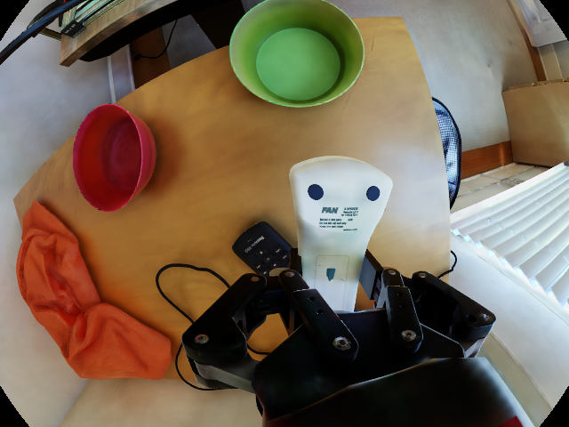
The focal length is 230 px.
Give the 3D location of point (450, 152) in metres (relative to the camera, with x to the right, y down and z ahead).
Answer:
(0.522, -0.192, 0.572)

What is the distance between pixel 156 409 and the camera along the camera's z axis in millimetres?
289

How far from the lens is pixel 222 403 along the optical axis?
0.306 metres

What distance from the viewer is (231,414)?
28.1 cm

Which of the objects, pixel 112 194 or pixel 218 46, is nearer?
pixel 112 194

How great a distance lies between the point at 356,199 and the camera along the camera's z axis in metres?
0.124

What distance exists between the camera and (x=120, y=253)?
269 millimetres

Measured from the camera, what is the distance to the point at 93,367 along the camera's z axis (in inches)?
9.00

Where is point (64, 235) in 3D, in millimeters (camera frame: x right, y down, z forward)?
(-361, 36, 251)

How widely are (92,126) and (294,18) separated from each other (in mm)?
261

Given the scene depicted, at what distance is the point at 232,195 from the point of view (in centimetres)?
24.5

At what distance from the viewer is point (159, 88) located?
212mm

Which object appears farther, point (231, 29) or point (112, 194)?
point (231, 29)

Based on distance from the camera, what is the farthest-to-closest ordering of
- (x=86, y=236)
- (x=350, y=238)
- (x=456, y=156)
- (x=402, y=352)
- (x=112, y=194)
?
(x=456, y=156) → (x=86, y=236) → (x=112, y=194) → (x=350, y=238) → (x=402, y=352)

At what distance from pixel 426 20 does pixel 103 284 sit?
162.3 cm

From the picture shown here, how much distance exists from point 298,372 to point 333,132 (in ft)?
0.714

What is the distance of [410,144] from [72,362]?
1.950 ft

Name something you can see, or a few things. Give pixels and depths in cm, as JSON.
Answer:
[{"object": "green bowl", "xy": [288, 56], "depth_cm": 20.1}, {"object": "white fan remote control", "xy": [336, 228], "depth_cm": 13.1}, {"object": "orange towel", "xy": [92, 331], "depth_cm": 24.3}]
